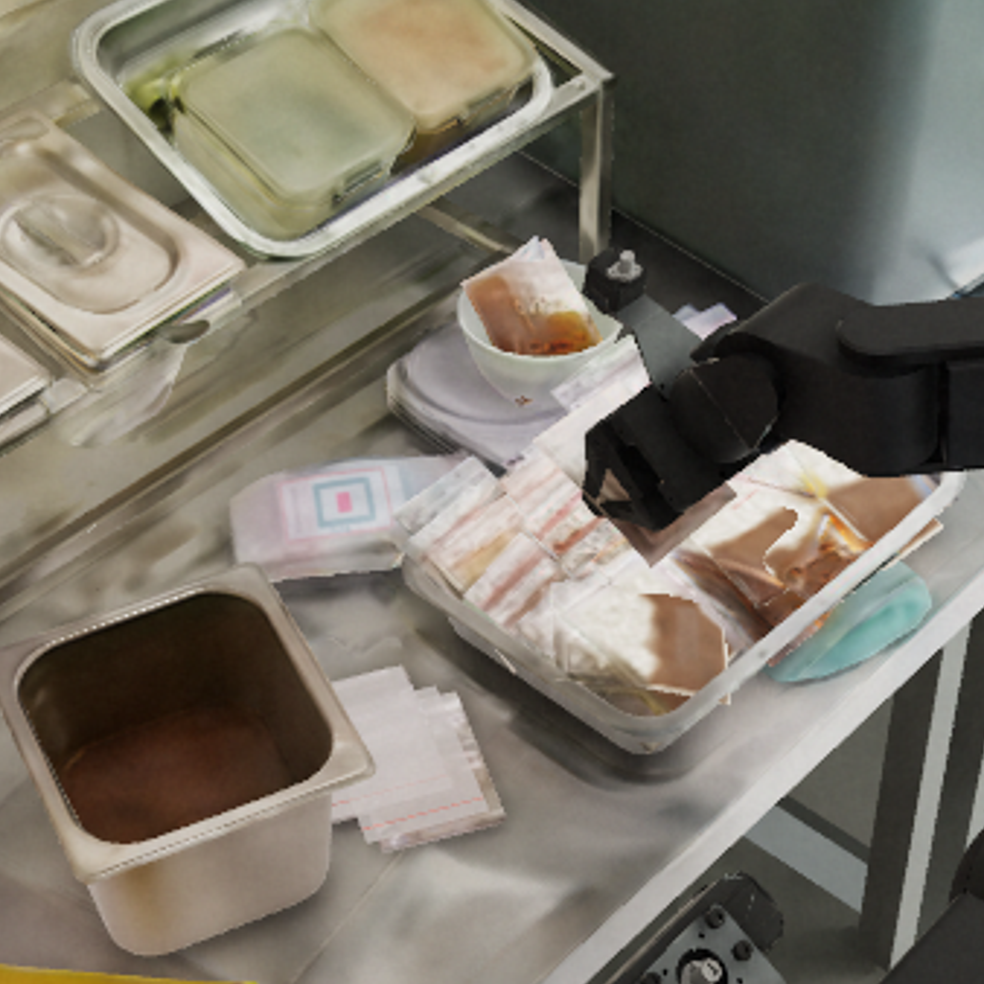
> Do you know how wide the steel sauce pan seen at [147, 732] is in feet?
0.5 ft.
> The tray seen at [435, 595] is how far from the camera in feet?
4.5 ft.
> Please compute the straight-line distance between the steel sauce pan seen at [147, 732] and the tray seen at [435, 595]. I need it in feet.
0.6 ft.
